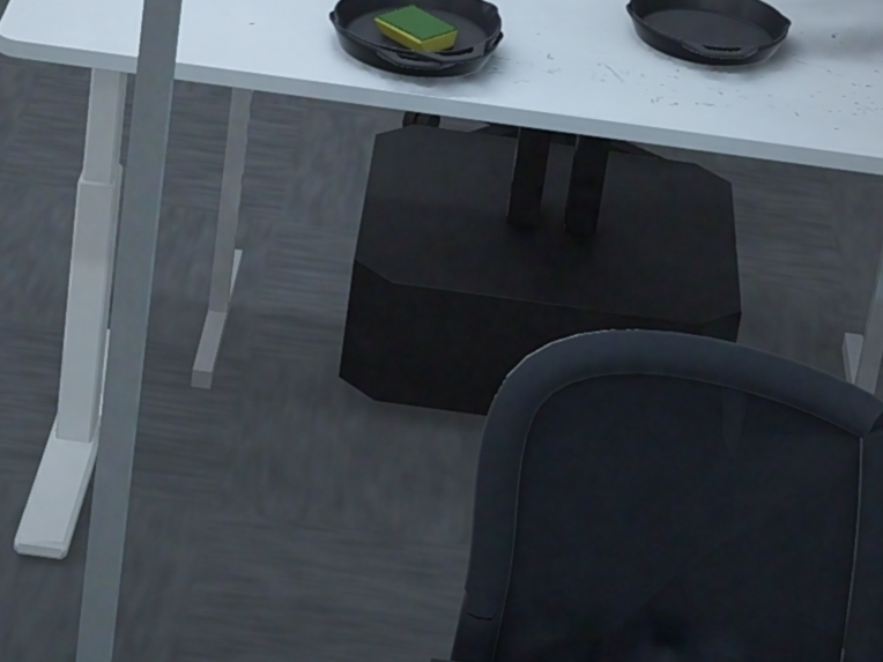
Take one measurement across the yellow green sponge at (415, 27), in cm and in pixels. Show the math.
Real size ≈ 9.9 cm
Opposite edges: (387, 12), (450, 47)
Size in pixels = √((450 − 387)² + (47 − 12)²) = 72 px
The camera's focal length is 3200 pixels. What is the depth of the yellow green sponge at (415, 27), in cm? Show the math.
Depth = focal length × real size ÷ size in pixels = 3200 × 9.9 ÷ 72 = 440.0 cm
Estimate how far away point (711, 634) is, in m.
3.045
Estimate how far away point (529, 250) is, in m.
5.053
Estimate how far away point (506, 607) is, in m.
3.020
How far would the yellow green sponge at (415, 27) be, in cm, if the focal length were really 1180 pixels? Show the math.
Depth = focal length × real size ÷ size in pixels = 1180 × 9.9 ÷ 72 = 162.2 cm
